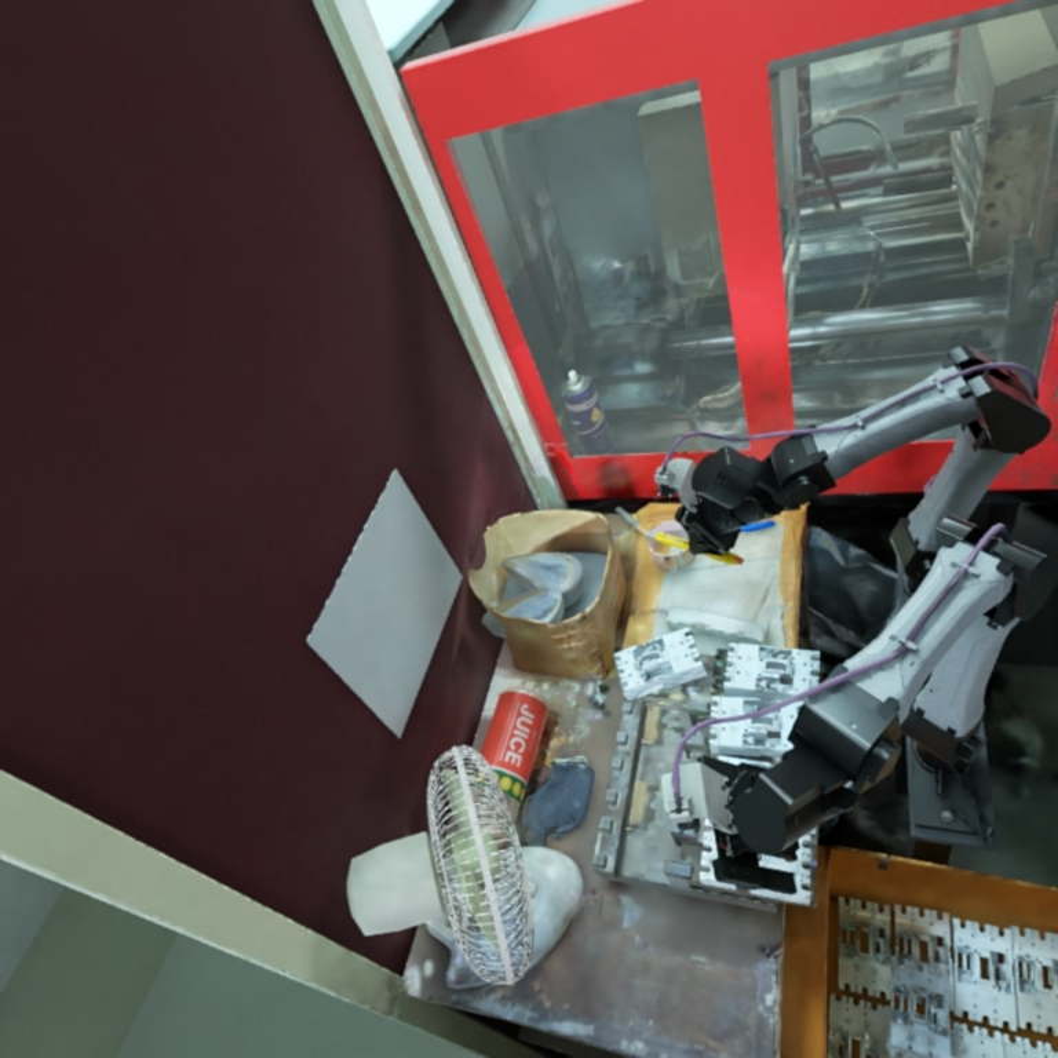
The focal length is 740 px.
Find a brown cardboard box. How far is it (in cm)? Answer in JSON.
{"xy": [543, 645], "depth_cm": 122.8}
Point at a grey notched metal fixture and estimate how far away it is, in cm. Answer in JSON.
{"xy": [613, 842], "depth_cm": 103.5}
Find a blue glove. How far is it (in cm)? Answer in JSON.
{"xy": [569, 781], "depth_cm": 116.7}
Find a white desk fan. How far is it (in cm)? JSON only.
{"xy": [396, 883], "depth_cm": 86.9}
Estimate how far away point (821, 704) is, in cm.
68.8
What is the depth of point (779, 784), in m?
0.651
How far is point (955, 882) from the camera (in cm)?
105.9
